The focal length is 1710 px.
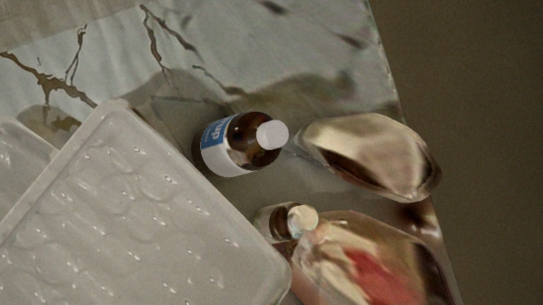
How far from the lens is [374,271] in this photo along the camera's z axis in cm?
192.4

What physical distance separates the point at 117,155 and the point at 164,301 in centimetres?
15.7

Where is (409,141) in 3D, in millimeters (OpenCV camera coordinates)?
(163, -13, 2025)

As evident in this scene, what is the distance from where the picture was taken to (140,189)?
5.756ft

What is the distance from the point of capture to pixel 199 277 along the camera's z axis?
1773 mm

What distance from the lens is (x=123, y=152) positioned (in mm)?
1751

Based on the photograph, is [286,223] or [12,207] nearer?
[12,207]

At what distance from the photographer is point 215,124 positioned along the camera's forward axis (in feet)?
6.199

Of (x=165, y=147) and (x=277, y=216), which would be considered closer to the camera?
(x=165, y=147)

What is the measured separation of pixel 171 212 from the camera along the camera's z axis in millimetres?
1768

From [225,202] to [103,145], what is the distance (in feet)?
0.474

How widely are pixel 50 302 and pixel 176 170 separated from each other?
0.642 feet

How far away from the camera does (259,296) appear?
1803 mm

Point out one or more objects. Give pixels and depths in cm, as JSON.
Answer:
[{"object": "small brown bottle", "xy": [271, 223], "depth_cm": 191.1}]

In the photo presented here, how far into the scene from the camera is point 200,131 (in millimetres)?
1919

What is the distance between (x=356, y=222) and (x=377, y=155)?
0.114 meters

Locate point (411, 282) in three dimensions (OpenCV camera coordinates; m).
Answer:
(0.160, 0.148, 1.945)
